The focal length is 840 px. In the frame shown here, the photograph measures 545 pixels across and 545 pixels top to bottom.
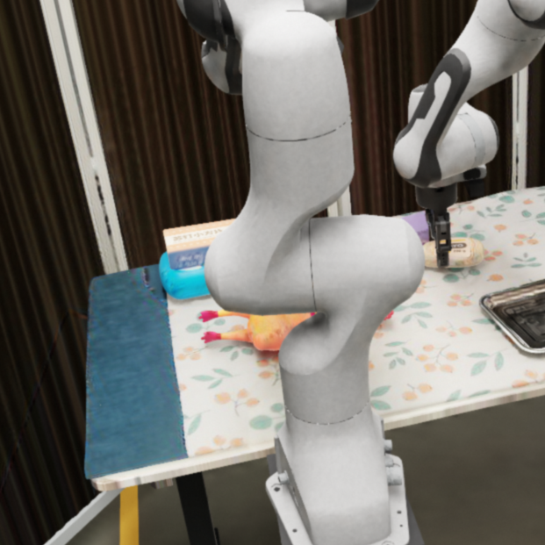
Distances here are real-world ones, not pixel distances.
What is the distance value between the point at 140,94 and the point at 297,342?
89.6 cm

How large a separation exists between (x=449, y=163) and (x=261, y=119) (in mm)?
594

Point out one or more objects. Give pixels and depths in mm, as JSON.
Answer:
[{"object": "silver metal tray", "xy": [541, 325], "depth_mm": 1399}]

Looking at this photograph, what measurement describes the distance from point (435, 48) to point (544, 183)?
503 mm

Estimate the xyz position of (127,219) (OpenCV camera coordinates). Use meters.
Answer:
(-0.321, -0.117, 1.854)

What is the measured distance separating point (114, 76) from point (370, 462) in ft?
3.33

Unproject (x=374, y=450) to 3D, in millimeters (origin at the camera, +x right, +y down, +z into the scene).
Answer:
(127, 221, 1053)

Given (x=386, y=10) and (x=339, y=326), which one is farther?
(x=386, y=10)

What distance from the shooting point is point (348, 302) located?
94.3 cm

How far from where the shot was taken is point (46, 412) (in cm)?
184.7

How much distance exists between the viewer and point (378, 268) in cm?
92.4

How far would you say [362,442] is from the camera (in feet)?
3.44

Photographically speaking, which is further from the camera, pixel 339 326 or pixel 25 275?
pixel 25 275

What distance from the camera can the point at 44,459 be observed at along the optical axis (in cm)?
187.7

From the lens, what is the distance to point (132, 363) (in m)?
1.44

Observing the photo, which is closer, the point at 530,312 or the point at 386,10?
the point at 530,312

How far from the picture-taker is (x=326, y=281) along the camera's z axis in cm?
93.1

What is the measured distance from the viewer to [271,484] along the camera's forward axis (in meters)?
1.14
